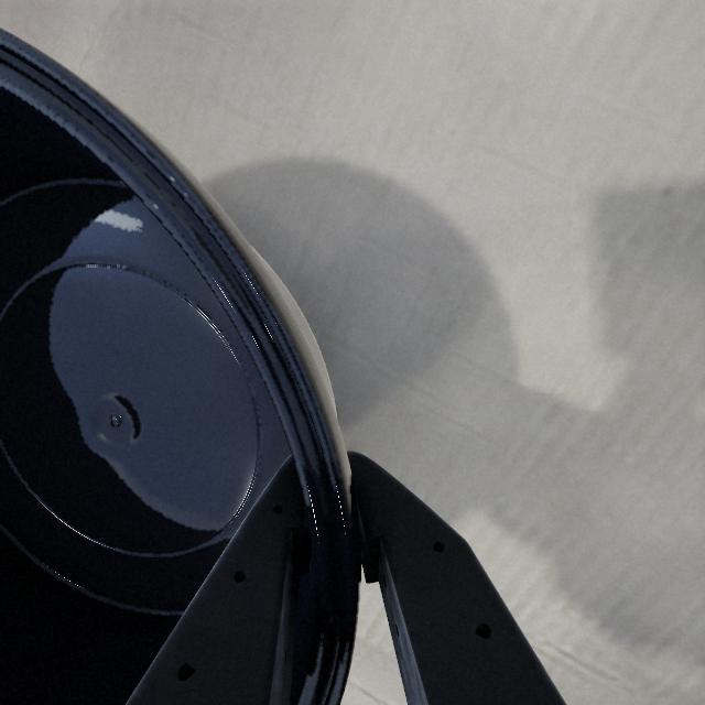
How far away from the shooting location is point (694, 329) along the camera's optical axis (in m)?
0.105

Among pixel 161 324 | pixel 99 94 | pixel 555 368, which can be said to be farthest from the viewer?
pixel 555 368

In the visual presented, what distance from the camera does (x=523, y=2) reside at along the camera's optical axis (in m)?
0.098

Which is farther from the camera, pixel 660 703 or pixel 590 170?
pixel 660 703

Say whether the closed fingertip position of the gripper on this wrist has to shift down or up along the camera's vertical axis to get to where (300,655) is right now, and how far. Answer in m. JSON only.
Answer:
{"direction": "down", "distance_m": 0.032}

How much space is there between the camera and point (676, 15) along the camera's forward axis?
0.302ft

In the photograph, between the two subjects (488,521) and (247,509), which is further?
(488,521)

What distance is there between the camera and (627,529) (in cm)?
12.0

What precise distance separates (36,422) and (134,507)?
3.6 cm

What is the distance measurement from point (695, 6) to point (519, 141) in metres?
0.047

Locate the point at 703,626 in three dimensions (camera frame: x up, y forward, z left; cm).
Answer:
(-8.9, 12.1, -11.5)

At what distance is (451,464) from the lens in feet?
0.417

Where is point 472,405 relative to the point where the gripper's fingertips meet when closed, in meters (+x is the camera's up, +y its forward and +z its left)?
(0.001, 0.049, -0.029)

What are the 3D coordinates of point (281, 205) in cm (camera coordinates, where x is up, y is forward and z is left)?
(4.8, 12.0, 2.3)

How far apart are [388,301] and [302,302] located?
0.029 m

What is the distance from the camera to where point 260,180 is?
0.120 meters

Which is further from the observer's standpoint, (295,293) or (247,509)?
(295,293)

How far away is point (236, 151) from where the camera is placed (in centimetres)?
12.0

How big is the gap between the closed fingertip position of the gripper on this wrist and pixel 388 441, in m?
0.058

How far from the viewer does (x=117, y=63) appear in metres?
0.121

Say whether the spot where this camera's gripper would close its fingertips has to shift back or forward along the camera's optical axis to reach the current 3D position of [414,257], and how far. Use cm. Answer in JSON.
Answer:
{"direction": "forward", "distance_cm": 4.3}

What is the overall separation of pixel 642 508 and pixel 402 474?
2.98 inches

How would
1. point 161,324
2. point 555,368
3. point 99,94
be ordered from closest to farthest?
point 99,94
point 161,324
point 555,368

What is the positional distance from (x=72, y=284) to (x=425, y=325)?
9.7 cm

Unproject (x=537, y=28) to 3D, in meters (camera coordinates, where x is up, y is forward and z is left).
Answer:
(0.086, 0.098, -0.049)

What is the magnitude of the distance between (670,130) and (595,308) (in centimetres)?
4.8

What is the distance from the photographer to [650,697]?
13.0cm
